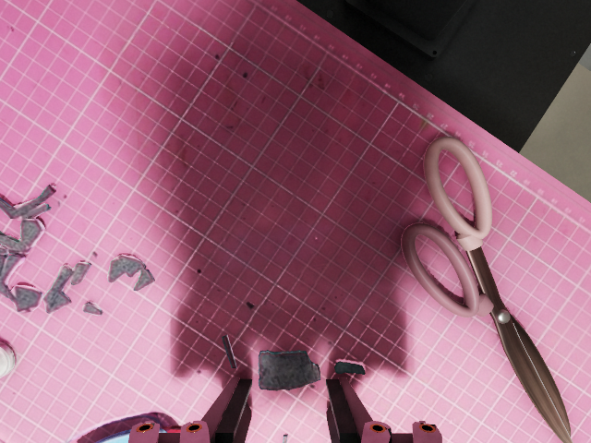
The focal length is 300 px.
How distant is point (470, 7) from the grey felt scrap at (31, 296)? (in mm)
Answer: 655 millimeters
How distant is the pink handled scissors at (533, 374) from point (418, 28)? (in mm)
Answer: 479 millimeters
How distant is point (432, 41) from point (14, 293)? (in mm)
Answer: 578 millimeters
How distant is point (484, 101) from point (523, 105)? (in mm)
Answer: 63 millimeters
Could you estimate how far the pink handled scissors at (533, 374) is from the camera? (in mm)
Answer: 174 millimeters
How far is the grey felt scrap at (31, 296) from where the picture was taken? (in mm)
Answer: 178 millimeters
